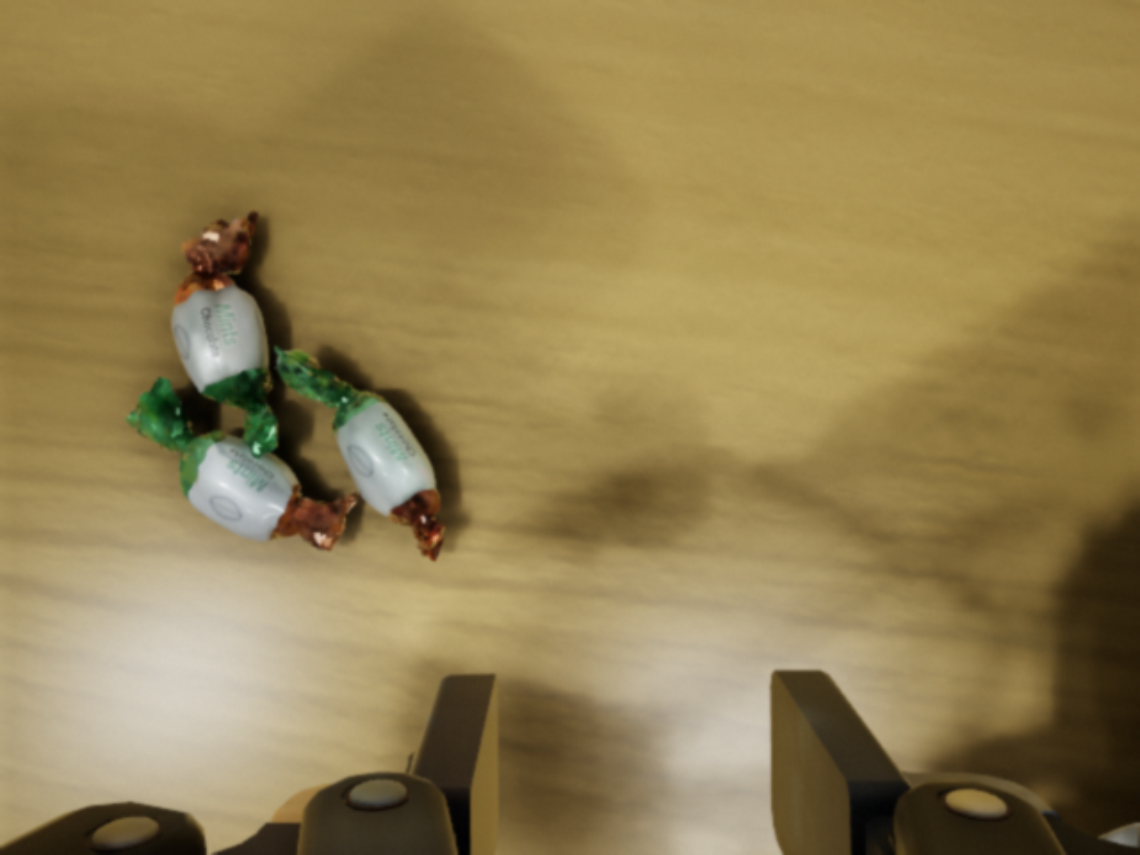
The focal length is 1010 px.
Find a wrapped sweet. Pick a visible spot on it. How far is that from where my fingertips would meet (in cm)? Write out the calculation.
Where the fingertips would meet: at (637, 748), depth ≈ 12.9 cm
Wrapped sweet: at (207, 337), depth ≈ 22.2 cm
Forward = object depth - fingertip depth = 22.2 - 12.9 = 9.3 cm
Right of the fingertips ≈ -8.9 cm
Down from the fingertips ≈ -6.1 cm
Total distance = √(forward² + right² + down²) = √(9.3² + (-8.9)² + (-6.1)²) = 14.2 cm
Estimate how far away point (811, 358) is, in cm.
24.5
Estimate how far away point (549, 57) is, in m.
0.25
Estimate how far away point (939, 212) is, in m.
0.25
